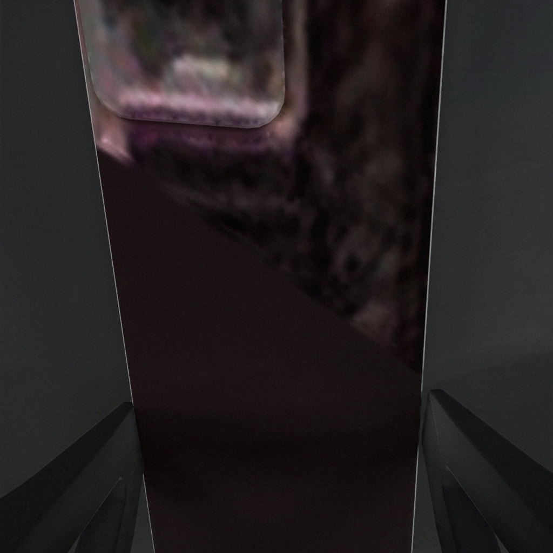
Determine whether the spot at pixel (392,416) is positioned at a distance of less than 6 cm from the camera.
no

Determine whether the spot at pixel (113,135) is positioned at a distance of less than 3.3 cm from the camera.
no

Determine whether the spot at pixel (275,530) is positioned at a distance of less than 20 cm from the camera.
yes

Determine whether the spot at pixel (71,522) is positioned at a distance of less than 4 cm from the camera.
no

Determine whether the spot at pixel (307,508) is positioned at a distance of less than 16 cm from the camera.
yes

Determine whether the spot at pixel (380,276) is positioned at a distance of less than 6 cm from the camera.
no

